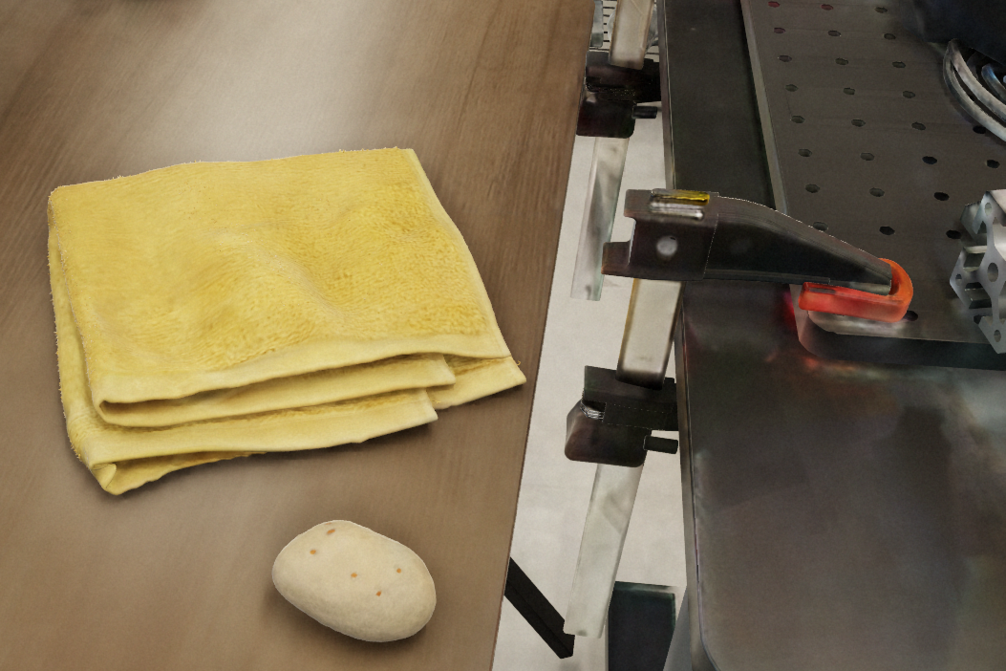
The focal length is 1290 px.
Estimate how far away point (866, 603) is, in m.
0.39
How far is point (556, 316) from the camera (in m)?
1.67
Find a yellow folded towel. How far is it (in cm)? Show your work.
Pixel: (178, 367)
Edge pixels: (58, 346), (472, 258)
Apparent size = sqrt((472 - 58)^2 + (346 - 258)^2) = 423 px
Actual size ≈ 18.4 cm
Distance = focal length * actual size / apparent size = 1290 * 18.4 / 423 = 56.1 cm
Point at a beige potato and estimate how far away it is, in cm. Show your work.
Pixel: (382, 588)
Edge pixels: (283, 548), (431, 615)
Apparent size = sqrt((431 - 283)^2 + (615 - 548)^2) = 162 px
Actual size ≈ 5.6 cm
Distance = focal length * actual size / apparent size = 1290 * 5.6 / 162 = 44.6 cm
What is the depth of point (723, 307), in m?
0.48
